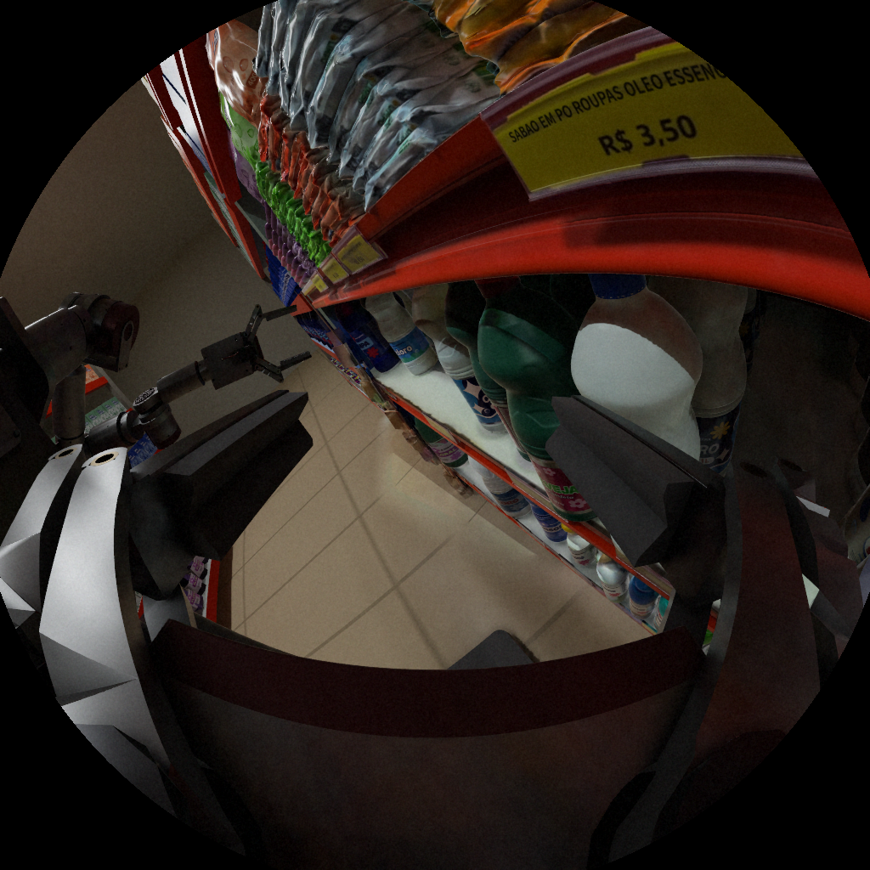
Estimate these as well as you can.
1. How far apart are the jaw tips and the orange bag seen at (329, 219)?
0.241 metres.
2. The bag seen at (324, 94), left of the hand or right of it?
Left.
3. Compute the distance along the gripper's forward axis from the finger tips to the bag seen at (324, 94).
0.032 metres.
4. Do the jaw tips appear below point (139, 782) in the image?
No.
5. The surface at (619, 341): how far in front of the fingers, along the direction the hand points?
0.010 metres.
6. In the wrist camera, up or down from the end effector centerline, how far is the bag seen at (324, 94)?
Up by 0.167 metres.
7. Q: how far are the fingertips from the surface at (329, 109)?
0.182 metres.
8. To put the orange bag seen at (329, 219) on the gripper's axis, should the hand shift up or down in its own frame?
Up.
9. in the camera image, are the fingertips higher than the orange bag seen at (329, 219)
No.
